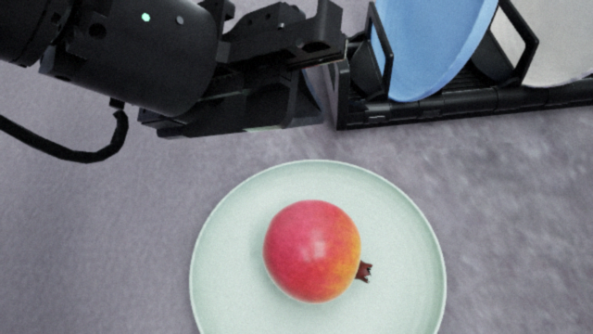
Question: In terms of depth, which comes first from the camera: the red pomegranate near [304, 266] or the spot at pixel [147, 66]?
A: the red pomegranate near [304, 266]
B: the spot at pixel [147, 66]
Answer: B

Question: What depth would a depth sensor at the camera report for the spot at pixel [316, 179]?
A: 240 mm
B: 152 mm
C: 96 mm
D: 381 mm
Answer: D

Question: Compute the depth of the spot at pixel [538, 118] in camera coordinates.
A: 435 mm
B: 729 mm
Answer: A

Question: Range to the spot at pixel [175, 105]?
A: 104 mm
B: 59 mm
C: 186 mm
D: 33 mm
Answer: C

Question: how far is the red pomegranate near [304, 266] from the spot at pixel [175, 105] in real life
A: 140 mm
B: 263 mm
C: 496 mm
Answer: A

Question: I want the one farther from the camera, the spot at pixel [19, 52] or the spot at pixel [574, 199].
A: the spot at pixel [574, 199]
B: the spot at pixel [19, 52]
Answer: A

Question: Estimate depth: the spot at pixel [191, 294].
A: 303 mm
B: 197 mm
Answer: A

